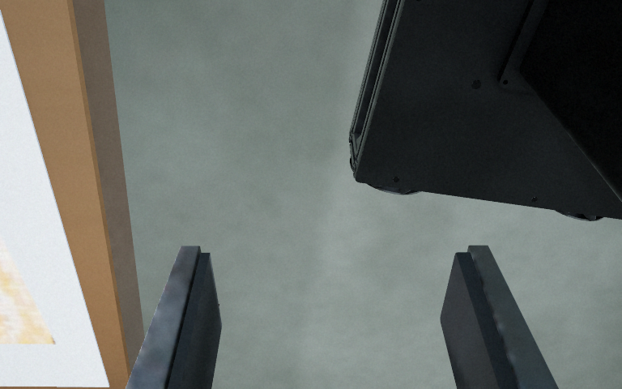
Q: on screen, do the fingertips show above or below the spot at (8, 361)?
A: Above
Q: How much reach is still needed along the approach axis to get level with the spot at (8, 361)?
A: Roughly 5.1 centimetres
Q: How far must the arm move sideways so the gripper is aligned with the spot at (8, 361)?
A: Left by 13.3 centimetres
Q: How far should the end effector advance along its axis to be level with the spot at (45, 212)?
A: Roughly 5.1 centimetres
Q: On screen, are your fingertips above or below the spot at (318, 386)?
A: Above
